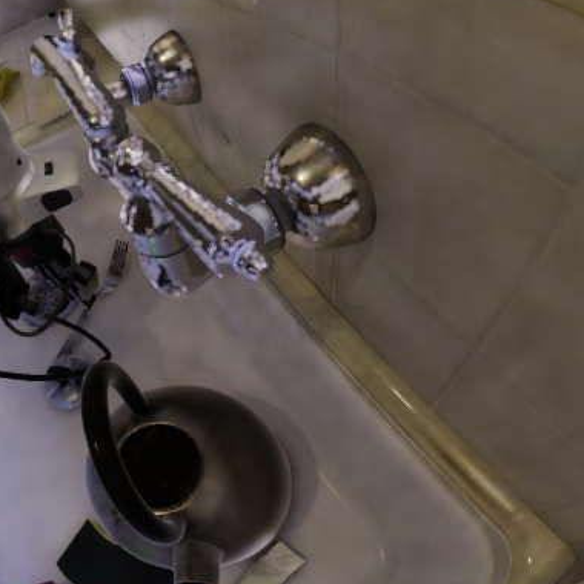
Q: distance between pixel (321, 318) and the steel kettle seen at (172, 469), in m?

0.246

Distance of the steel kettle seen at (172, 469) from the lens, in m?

0.417

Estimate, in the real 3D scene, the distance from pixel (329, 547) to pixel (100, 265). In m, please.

0.486

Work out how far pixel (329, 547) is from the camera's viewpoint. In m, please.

0.370

